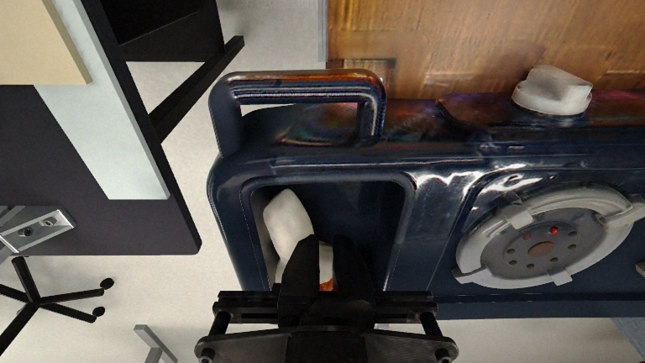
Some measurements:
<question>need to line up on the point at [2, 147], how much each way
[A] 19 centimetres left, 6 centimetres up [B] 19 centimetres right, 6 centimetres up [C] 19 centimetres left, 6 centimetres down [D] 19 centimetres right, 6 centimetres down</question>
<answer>A</answer>
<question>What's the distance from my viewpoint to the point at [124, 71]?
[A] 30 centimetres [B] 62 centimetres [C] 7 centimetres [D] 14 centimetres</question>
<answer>D</answer>
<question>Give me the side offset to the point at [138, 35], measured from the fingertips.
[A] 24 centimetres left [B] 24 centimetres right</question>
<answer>A</answer>
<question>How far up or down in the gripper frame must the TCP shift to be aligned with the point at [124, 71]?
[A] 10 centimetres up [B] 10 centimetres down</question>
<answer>A</answer>
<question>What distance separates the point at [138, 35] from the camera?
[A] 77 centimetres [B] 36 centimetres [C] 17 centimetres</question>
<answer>B</answer>
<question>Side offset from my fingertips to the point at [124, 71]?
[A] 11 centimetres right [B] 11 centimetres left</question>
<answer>B</answer>
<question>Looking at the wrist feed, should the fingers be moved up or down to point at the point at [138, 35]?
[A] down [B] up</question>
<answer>B</answer>
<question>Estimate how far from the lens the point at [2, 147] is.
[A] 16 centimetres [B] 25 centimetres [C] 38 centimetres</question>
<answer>A</answer>
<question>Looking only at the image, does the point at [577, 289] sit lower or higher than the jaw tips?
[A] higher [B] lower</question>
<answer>B</answer>
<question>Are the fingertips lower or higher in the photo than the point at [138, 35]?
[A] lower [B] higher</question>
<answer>A</answer>
